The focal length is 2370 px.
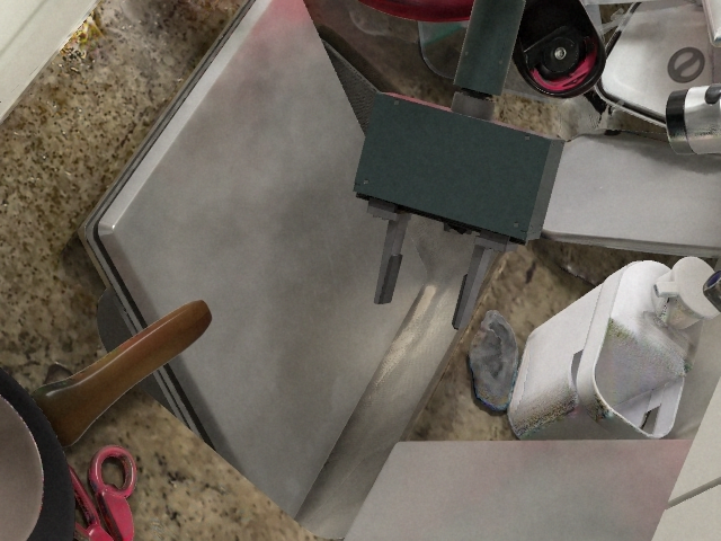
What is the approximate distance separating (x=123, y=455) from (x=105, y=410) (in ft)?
0.15

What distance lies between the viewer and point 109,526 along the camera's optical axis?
178.9 cm

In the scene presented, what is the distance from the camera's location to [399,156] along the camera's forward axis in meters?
1.90

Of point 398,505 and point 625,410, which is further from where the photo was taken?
point 625,410

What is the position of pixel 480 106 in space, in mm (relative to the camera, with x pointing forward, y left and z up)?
(1882, -95, 130)

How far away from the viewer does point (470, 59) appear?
1.88 m

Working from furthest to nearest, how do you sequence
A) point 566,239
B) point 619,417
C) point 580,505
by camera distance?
1. point 566,239
2. point 619,417
3. point 580,505

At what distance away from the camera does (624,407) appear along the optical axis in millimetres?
2094

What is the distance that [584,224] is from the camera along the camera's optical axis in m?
2.17

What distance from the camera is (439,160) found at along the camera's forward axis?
1887 mm

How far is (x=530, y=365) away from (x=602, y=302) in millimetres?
99

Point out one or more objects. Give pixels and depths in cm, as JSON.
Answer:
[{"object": "grey scrubber", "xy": [490, 363], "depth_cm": 208.8}, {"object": "pink scissors", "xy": [118, 506], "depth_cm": 179.7}]

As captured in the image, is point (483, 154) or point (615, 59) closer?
point (483, 154)

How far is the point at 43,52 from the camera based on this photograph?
8.677ft

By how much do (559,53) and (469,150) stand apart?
10.16 inches

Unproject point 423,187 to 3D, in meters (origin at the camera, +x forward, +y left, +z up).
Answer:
(1.893, -0.050, 0.066)

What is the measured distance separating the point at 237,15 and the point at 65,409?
0.44m

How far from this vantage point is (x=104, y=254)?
1.87 metres
